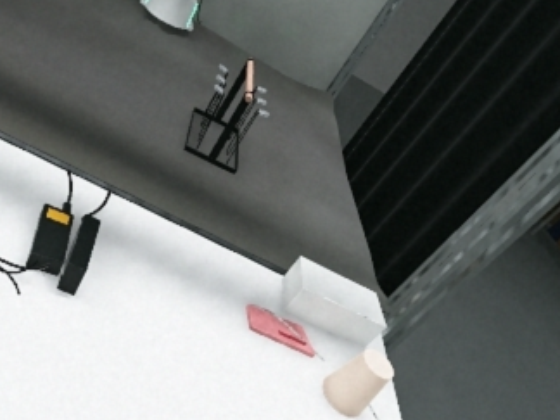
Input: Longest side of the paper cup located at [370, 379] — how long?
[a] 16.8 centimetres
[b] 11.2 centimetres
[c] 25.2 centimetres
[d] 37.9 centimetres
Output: b
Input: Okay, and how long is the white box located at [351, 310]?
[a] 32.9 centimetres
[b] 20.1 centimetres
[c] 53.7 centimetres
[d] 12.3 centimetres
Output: b
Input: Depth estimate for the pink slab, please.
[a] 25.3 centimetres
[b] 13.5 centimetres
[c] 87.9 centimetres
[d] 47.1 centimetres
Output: c
